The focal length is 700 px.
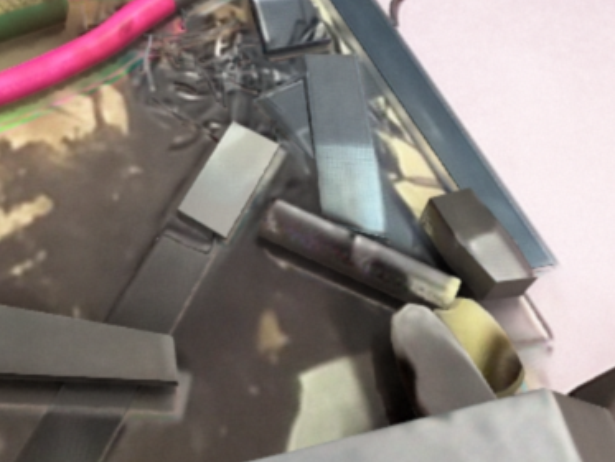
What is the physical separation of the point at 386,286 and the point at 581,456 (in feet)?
0.333

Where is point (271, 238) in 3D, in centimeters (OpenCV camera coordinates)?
(-1.3, 0.3, 25.2)

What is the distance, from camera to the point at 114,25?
0.288 meters

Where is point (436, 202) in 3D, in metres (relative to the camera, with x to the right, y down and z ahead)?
(0.046, -0.010, 0.254)

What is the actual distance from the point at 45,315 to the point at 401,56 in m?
0.180

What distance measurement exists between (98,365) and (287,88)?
137 mm

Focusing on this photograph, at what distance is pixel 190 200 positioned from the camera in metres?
0.260

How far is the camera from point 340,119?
0.943 ft

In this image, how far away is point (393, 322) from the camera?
23.0 cm

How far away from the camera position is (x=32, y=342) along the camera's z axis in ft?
0.721

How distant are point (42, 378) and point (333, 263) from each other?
0.102 metres

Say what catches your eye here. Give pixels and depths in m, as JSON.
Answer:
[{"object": "flat metal strip", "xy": [340, 114], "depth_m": 0.289}, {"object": "metal punch", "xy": [320, 236], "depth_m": 0.246}, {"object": "small metal strip", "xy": [234, 174], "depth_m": 0.268}]

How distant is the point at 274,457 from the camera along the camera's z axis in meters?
0.144

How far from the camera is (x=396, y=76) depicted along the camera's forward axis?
0.304 metres

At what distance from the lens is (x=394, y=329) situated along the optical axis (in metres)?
0.228
